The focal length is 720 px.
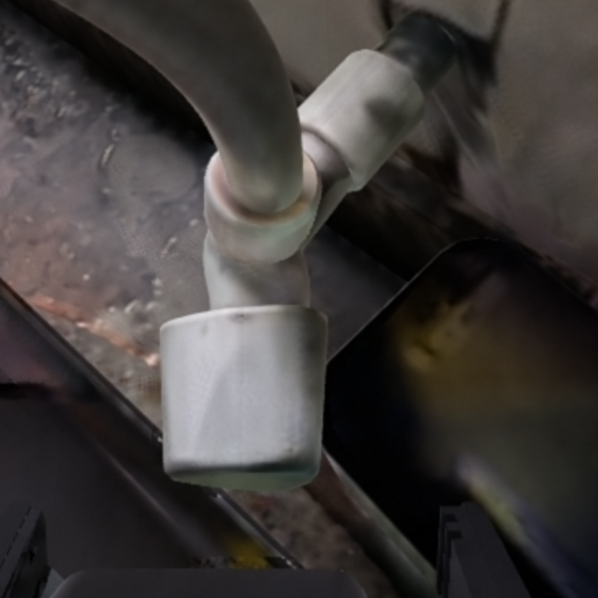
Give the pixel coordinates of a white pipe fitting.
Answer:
(218, 363)

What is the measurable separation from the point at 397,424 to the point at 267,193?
10.2 centimetres

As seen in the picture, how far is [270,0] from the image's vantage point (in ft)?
0.917

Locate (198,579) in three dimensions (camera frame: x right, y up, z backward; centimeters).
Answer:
(-0.7, -2.0, -5.6)

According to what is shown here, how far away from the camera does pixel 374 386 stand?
0.777 ft

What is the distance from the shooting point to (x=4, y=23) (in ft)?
1.466

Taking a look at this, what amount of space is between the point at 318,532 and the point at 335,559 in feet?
0.040

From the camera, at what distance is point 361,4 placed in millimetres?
242

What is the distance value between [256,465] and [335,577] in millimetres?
116

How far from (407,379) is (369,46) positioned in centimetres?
12.2

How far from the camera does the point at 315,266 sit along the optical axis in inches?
14.85

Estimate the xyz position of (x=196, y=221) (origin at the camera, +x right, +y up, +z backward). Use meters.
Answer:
(-0.056, 0.043, -0.389)

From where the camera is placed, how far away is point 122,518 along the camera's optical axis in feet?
1.509

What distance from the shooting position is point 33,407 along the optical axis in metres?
0.485

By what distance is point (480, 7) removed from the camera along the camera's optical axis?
0.206 m
